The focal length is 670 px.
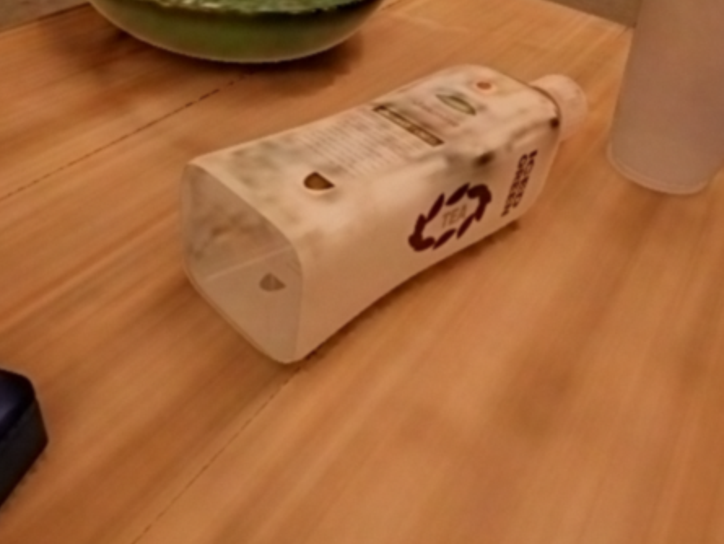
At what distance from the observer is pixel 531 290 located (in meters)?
0.284

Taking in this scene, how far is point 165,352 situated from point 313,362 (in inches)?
2.05

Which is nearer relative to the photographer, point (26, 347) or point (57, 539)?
point (57, 539)

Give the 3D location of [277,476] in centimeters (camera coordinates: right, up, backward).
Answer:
(-2.6, -6.2, -20.4)

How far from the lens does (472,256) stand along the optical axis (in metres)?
0.296

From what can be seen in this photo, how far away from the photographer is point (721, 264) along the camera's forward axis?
1.039ft

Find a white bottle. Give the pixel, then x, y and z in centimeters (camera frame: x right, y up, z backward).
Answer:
(425, 150), at (2.3, 4.4, -24.2)

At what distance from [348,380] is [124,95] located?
0.221 m

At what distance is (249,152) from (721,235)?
242 millimetres

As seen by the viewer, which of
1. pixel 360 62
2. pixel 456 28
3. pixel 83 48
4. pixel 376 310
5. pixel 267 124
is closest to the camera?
pixel 376 310

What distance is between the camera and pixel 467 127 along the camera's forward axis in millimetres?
260

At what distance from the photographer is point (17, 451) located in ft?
0.598

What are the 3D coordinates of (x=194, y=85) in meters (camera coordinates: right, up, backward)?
(-0.096, 0.107, -0.377)

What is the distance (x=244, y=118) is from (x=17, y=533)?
0.777ft

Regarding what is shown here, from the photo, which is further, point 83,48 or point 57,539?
point 83,48

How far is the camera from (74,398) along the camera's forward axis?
21.4 centimetres

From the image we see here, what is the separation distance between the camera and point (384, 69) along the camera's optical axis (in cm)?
42.5

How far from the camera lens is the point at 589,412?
0.240m
